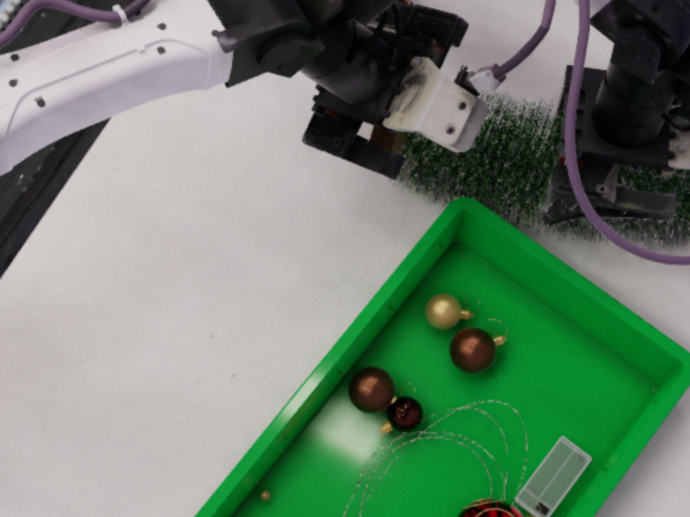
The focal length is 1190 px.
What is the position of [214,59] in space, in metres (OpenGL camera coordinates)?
(-0.086, 0.131, -0.787)

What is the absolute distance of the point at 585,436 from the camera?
997 millimetres

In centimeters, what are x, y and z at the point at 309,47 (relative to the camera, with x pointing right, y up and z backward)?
(-2.4, 14.7, -83.2)

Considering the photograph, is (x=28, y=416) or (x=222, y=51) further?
(x=28, y=416)

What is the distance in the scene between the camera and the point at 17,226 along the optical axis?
1086mm

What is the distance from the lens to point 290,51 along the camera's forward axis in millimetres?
820

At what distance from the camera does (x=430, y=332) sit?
40.53 inches

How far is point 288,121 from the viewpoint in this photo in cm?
110.7

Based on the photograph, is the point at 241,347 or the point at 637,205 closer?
the point at 637,205

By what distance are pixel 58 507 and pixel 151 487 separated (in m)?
0.081

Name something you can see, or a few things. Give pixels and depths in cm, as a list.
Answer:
- string lights (558, 468): 97.2 cm
- matte dark brown ball ornament (378, 391): 97.6 cm
- glossy dark brown ball ornament (405, 410): 97.8 cm

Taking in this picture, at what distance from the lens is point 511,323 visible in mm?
1029

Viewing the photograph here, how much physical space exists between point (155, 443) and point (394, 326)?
0.756ft

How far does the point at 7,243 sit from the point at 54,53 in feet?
1.227

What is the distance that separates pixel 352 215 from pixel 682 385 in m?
0.325

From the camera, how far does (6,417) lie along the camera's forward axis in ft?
3.382

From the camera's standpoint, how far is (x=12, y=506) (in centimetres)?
100.7

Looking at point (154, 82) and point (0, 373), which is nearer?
point (154, 82)
